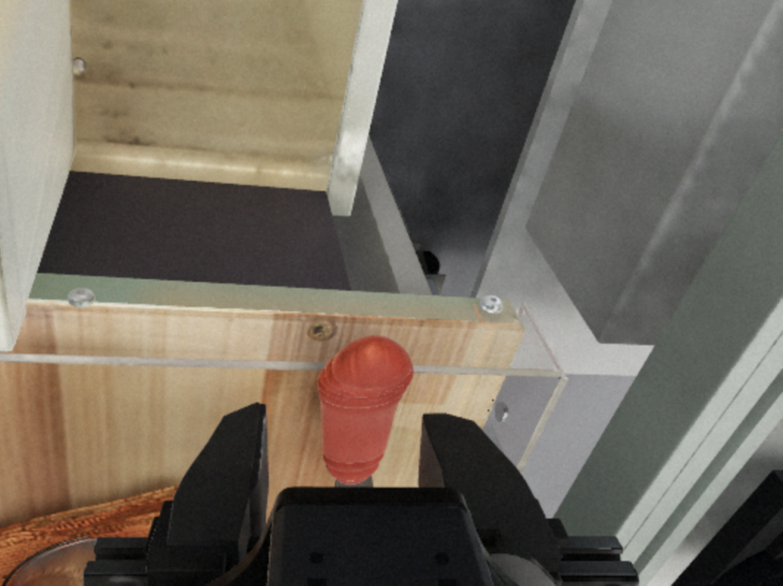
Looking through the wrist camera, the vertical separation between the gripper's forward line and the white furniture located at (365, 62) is 8.3 cm up.
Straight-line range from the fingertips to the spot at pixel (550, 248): 43.7 cm.
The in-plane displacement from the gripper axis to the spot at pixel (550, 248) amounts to 18.3 cm to the right and 7.8 cm down.
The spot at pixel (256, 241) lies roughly 8.3 cm from the fingertips.
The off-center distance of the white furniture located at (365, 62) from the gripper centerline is 0.9 cm to the right.
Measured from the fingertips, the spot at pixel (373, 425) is 1.6 cm away.
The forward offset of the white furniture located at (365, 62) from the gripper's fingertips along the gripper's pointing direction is 10.0 cm.
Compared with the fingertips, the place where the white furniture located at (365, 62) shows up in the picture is higher.
